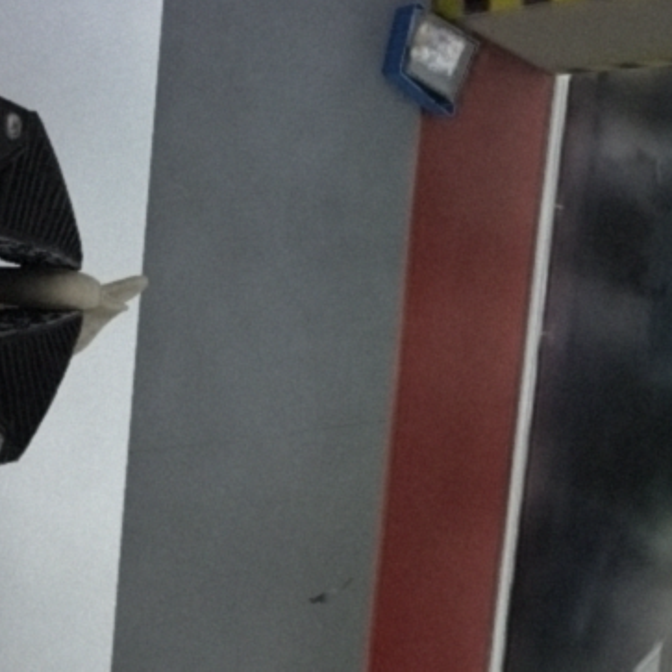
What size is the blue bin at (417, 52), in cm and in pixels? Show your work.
Real size ~ 24.4 cm
Opposite edges: (388, 43), (468, 72)
Size in pixels = sqrt((468 - 388)**2 + (72 - 43)**2) = 85 px
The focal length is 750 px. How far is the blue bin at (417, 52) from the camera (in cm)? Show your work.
Distance = focal length * real size / size in pixels = 750 * 24.4 / 85 = 215.3 cm
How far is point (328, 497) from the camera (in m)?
2.076
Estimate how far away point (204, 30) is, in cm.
158.2
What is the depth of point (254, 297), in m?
1.777
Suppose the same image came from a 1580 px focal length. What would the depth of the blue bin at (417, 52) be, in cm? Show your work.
Distance = focal length * real size / size in pixels = 1580 * 24.4 / 85 = 453.6 cm
